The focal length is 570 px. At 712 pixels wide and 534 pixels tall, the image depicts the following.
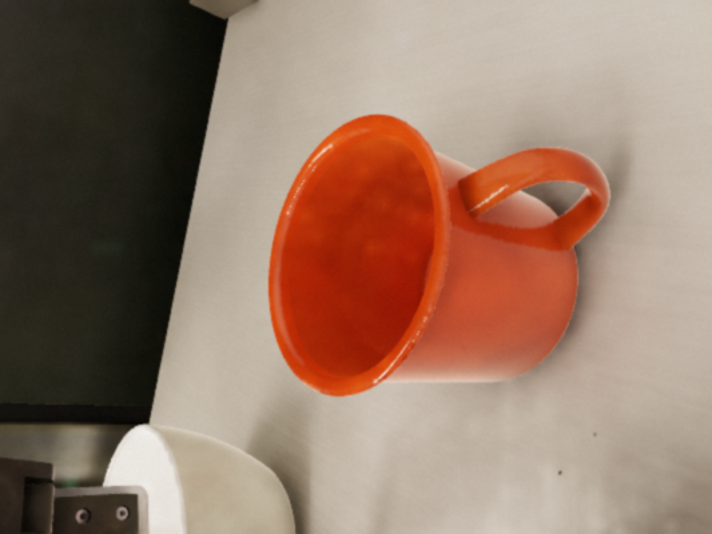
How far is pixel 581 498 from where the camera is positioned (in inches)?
7.52

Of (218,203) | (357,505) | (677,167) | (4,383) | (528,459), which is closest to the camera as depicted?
(677,167)

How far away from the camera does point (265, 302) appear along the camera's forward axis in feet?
1.246

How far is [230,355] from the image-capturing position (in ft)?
1.333

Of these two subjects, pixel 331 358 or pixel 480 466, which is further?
pixel 480 466

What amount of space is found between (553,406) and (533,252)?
0.060 m

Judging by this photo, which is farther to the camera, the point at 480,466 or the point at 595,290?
the point at 480,466

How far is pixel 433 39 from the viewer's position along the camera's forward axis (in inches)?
11.36

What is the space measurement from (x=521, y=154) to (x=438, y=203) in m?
0.029

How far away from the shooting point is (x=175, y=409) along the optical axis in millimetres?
466

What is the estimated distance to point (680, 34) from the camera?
0.190m

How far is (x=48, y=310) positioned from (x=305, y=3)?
1.142 feet

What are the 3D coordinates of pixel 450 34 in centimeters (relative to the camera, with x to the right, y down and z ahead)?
(4.7, -11.5, 27.9)

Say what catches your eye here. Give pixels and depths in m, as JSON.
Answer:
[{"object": "red cup", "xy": [349, 318], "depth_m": 0.229}]

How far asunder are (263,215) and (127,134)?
0.224 metres

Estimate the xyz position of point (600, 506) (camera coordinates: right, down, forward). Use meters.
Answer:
(0.081, 0.079, 0.186)

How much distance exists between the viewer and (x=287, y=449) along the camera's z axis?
33.2 cm

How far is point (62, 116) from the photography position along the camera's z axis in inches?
19.97
